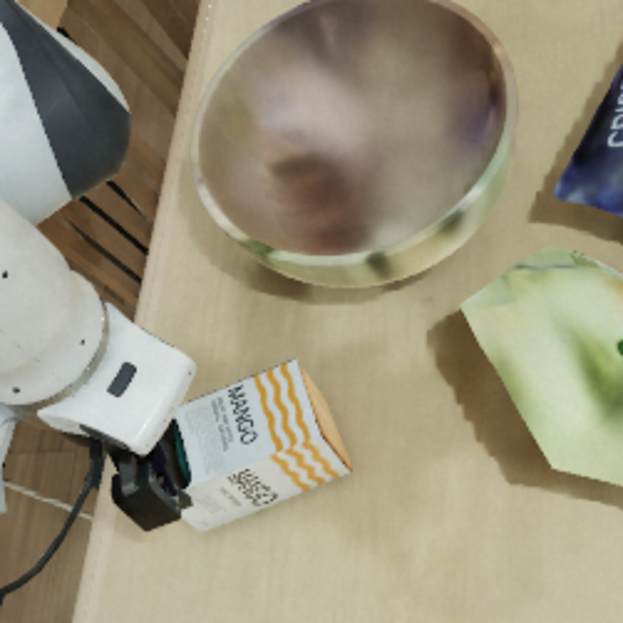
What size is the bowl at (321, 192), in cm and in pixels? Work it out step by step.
True span ≈ 27.7 cm
Edge pixels: (244, 250), (477, 17)
Apparent span = sqrt((477 - 244)^2 + (250 - 17)^2) = 330 px
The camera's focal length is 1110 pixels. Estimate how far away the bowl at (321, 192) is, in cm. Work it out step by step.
Depth = focal length * true span / apparent span = 1110 * 27.7 / 330 = 93.2 cm
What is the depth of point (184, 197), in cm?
107.6
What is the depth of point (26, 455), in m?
1.86
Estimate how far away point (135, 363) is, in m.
0.66
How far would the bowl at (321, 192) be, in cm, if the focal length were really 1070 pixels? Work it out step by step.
Depth = focal length * true span / apparent span = 1070 * 27.7 / 330 = 89.8 cm
